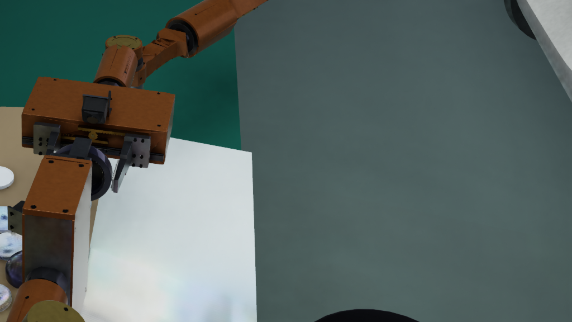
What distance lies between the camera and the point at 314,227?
8.566 feet

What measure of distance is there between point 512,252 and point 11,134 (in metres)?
1.590

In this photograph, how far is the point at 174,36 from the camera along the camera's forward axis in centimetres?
133.5

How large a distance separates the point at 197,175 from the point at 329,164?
148.0 cm

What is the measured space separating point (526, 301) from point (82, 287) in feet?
5.720

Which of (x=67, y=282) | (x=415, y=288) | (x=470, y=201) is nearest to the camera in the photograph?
(x=67, y=282)

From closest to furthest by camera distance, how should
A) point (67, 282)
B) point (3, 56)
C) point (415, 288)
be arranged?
point (67, 282)
point (3, 56)
point (415, 288)

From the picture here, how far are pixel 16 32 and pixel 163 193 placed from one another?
515mm

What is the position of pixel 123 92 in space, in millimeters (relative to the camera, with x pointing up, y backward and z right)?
(77, -1117, -183)

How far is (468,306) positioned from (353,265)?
300mm

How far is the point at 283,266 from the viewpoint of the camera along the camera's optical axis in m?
2.462

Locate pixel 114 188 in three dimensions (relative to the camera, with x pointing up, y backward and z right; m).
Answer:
(-0.028, -1.006, -0.175)

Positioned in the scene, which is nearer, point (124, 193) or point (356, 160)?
point (124, 193)

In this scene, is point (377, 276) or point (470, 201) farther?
point (470, 201)

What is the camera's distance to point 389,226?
8.725 ft

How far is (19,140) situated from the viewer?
1427 mm

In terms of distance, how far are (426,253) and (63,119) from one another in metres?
1.668

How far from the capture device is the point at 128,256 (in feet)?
4.098

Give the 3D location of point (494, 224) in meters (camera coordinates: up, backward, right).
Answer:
(-0.175, -2.735, 0.577)

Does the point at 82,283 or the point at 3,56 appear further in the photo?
the point at 3,56

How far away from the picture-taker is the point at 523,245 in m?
2.670

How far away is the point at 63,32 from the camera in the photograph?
172.0 centimetres

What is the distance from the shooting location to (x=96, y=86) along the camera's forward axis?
111.9 centimetres
